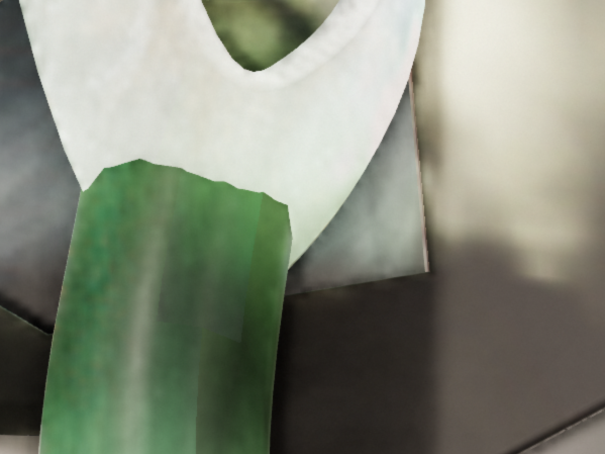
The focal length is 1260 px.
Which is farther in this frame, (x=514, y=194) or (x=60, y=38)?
(x=514, y=194)

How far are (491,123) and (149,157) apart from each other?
0.05 m

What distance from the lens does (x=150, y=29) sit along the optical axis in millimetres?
130

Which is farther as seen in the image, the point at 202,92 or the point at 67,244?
the point at 67,244

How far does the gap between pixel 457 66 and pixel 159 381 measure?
6.2 centimetres

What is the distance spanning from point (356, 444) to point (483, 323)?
21mm

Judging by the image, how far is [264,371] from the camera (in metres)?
0.13

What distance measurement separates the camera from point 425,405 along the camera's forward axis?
0.15 m

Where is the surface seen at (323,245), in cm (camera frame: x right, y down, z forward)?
(0.3, 0.2, 15.9)

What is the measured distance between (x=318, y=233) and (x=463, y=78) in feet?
0.10

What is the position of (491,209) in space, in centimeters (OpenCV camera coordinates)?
(2.3, -0.2, 15.6)

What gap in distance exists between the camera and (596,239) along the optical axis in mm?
154

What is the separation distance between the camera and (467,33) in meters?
0.16

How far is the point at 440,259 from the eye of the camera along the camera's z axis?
15.3 centimetres

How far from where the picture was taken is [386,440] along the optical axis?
146 millimetres

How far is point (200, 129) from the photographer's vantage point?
131mm
